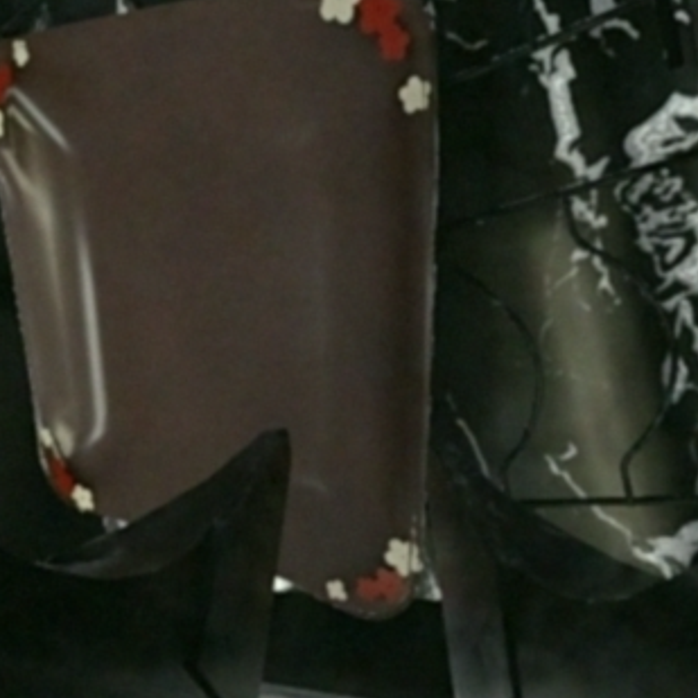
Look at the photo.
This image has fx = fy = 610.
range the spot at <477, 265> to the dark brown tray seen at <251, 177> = 8 centimetres
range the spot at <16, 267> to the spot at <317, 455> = 15 centimetres
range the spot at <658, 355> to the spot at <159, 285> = 17 centimetres
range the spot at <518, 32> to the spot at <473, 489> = 14 centimetres
